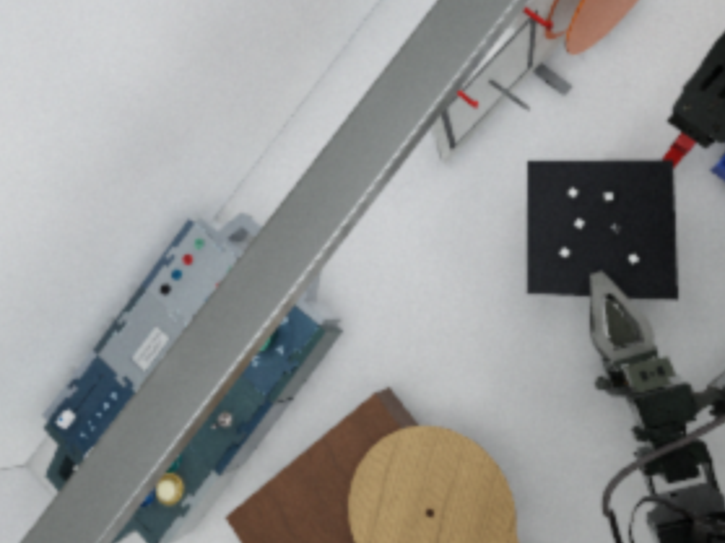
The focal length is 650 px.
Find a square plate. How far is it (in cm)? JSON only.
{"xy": [570, 274], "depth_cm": 65.1}
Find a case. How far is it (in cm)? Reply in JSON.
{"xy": [318, 539], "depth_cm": 66.8}
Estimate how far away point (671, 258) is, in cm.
63.1
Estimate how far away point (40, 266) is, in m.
0.654
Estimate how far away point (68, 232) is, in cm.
65.7
